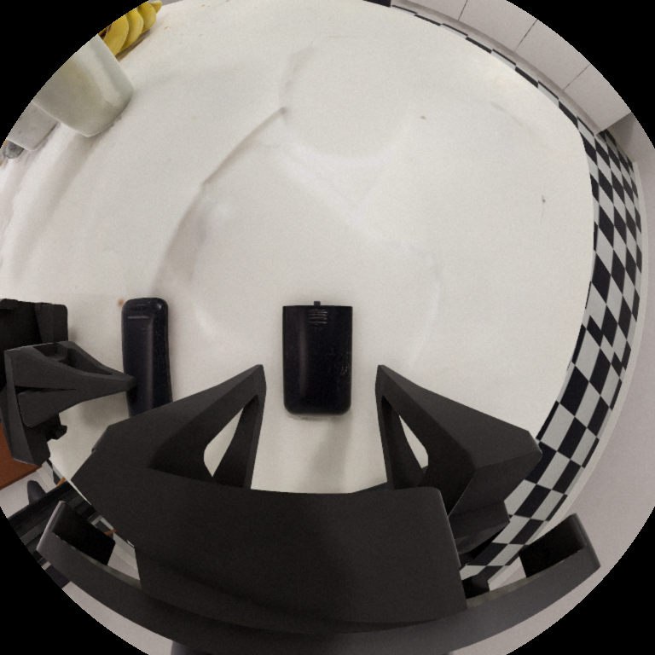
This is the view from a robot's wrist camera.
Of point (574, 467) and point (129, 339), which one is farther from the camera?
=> Point (574, 467).
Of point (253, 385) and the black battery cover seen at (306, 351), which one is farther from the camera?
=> The black battery cover seen at (306, 351).
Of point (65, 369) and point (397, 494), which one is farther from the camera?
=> Point (65, 369).
